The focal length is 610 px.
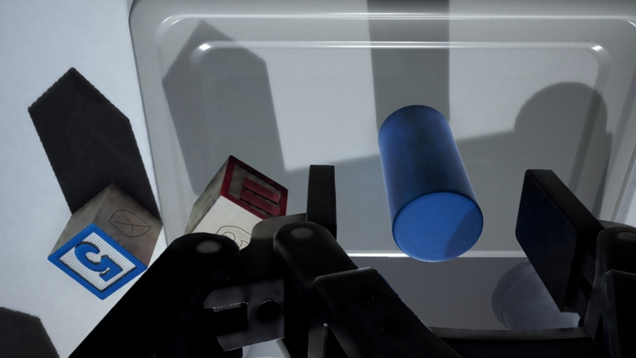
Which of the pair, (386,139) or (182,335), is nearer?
(182,335)

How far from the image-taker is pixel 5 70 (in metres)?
0.235

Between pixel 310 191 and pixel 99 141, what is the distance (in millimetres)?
138

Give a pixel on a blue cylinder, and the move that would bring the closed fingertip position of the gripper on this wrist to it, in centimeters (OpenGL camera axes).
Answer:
(411, 135), offset (0.4, 2.1, -4.7)

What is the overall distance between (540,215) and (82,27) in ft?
0.569

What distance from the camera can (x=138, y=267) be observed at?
250 millimetres

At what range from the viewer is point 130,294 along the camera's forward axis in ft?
0.338

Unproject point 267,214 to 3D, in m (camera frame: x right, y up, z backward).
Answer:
(-0.020, -0.014, -0.239)

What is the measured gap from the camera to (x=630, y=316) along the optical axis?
0.308 ft

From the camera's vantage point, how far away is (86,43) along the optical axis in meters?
0.229

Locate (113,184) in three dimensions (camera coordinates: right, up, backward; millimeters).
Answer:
(-88, -2, -261)

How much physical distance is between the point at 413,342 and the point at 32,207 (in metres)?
0.232

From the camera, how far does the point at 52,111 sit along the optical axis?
245mm

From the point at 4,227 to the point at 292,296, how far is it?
0.207 m

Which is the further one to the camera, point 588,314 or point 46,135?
point 46,135

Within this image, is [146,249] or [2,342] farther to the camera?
[2,342]

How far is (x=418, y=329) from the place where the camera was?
9.0cm

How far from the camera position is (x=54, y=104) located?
24.3 cm
